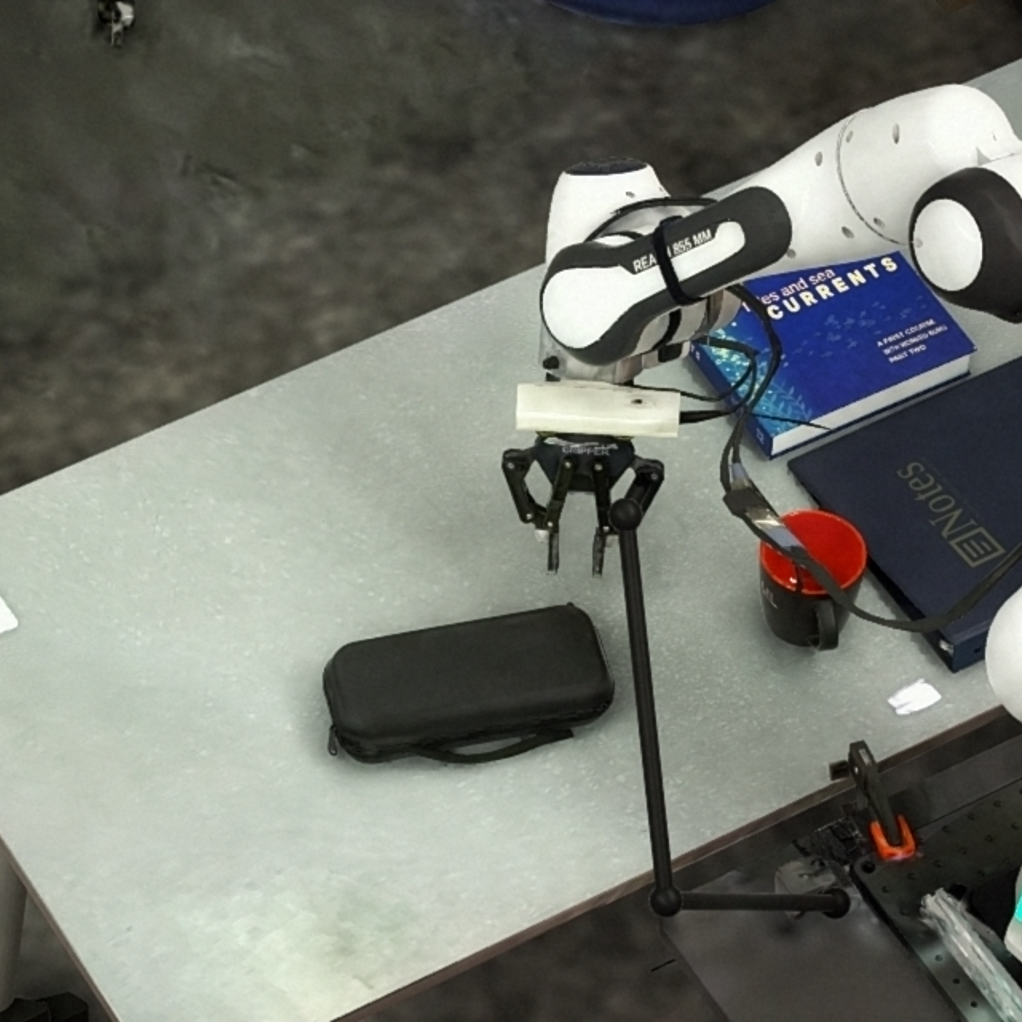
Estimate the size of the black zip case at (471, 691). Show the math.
Actual size ≈ 23.4 cm
Opposite edges: (330, 717), (609, 667)
Apparent size = √((609 − 330)² + (717 − 667)²) = 283 px
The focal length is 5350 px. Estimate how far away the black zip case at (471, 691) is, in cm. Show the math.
Depth = focal length × actual size / apparent size = 5350 × 23.4 / 283 = 442.4 cm
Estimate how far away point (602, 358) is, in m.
4.244
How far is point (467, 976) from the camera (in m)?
5.197
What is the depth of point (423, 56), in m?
5.976
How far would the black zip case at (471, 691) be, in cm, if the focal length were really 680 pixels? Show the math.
Depth = focal length × actual size / apparent size = 680 × 23.4 / 283 = 56.2 cm
